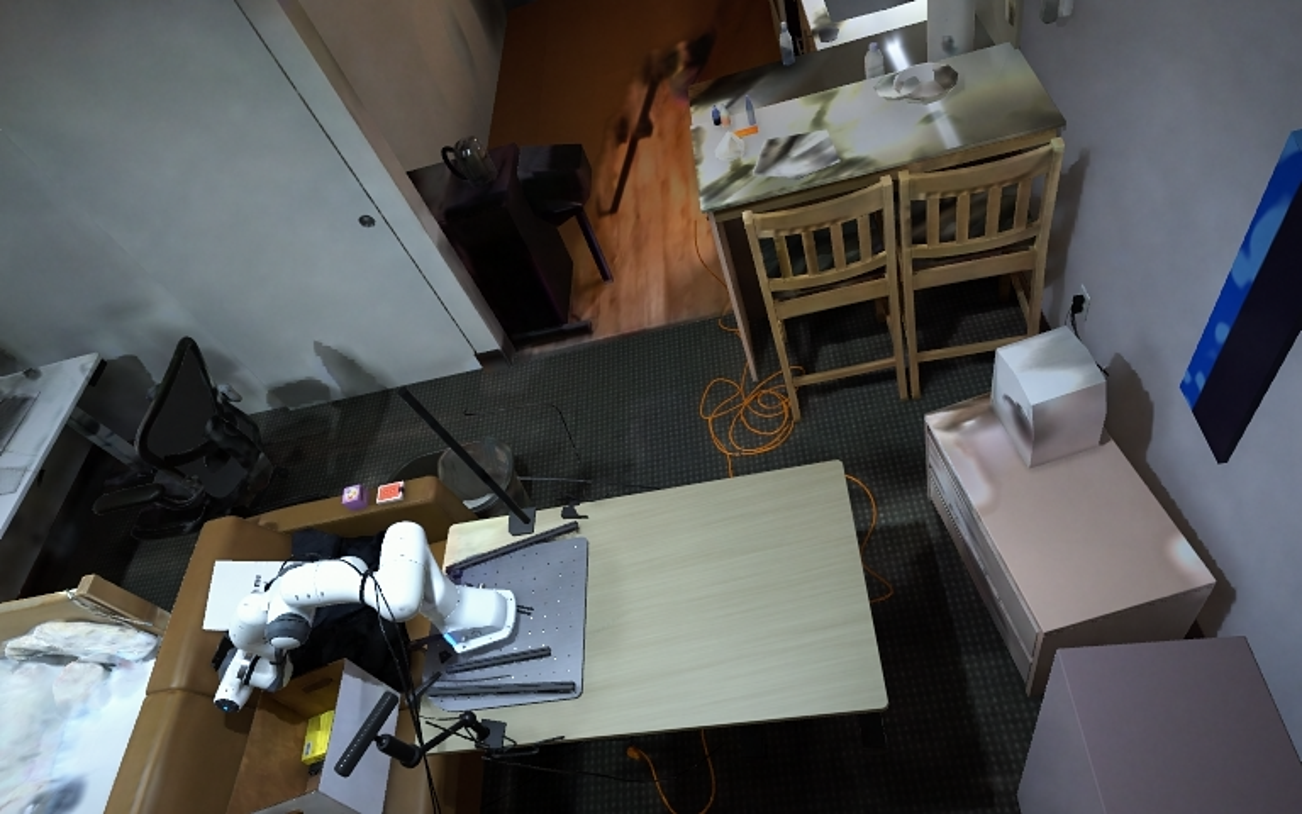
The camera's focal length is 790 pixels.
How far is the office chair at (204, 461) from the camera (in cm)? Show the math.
Actual size ≈ 63.3 cm
Endpoints: (135, 522), (252, 420)
Apparent size = √((252 − 135)² + (522 − 420)²) = 155 px
Depth = focal length × actual size / apparent size = 790 × 63.3 / 155 = 322.6 cm
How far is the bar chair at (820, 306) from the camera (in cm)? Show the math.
Actual size ≈ 46.0 cm
Endpoints: (770, 319), (898, 287)
Apparent size = √((898 − 770)² + (319 − 287)²) = 132 px
Depth = focal length × actual size / apparent size = 790 × 46.0 / 132 = 275.3 cm
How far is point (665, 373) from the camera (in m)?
3.669
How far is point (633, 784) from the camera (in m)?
2.614
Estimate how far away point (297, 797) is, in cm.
208.6
